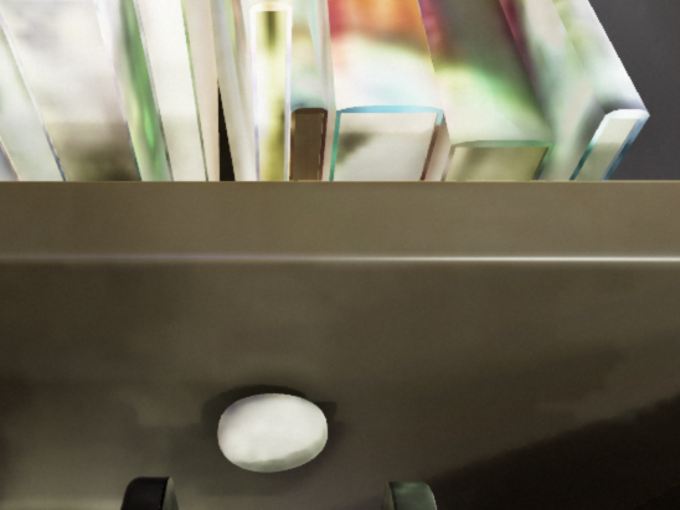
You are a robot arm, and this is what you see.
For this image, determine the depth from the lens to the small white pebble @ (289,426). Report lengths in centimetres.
The range from the camera to the small white pebble @ (289,426) is 9.8 cm.
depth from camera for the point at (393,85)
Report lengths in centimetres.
Measured from the camera, the point at (393,85) is 17.2 cm away.
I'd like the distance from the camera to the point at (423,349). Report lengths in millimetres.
Along the camera's viewing axis, the point at (423,349) is 99 mm out.
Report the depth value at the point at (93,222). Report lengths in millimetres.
The point at (93,222) lies at roughly 79 mm from the camera.
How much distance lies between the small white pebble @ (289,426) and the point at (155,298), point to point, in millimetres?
The straight-line distance between the small white pebble @ (289,426) and the point at (155,298) is 34 mm.
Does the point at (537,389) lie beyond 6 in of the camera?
No
